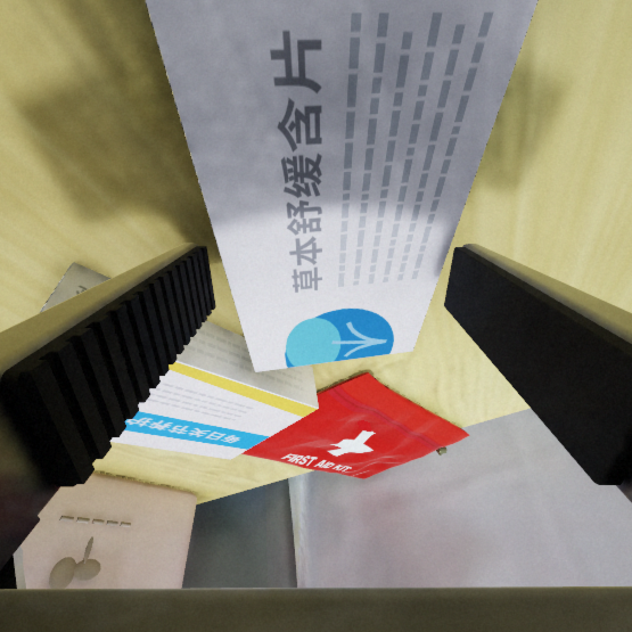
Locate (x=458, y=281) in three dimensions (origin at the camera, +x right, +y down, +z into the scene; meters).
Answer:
(0.042, -0.010, 0.089)

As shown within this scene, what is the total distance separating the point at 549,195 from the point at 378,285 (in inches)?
3.10

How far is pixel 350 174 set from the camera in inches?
3.07

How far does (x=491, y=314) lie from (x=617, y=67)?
0.295 feet

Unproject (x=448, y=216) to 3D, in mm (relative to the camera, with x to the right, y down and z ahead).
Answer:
(41, -31, 91)

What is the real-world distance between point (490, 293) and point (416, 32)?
0.057 m

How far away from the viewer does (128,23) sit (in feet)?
0.222

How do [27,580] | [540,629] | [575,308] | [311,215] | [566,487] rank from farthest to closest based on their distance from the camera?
[566,487], [27,580], [311,215], [575,308], [540,629]

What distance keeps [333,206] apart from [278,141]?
0.87 inches

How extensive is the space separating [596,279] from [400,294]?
5.02 inches

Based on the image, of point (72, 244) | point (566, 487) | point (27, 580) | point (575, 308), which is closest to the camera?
point (575, 308)

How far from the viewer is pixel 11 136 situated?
0.266 feet

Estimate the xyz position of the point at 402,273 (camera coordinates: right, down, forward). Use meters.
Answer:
(0.031, -0.015, 0.107)

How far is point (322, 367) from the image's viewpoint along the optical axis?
186 mm

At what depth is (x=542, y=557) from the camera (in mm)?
296

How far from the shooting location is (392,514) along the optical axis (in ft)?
1.147

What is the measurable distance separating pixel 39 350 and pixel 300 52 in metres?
0.068

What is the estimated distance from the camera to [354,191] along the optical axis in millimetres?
82

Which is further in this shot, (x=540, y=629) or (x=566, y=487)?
(x=566, y=487)

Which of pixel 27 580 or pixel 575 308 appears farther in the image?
pixel 27 580

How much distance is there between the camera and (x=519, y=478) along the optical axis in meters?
0.338

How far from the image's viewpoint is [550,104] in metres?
0.091

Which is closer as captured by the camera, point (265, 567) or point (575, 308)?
point (575, 308)
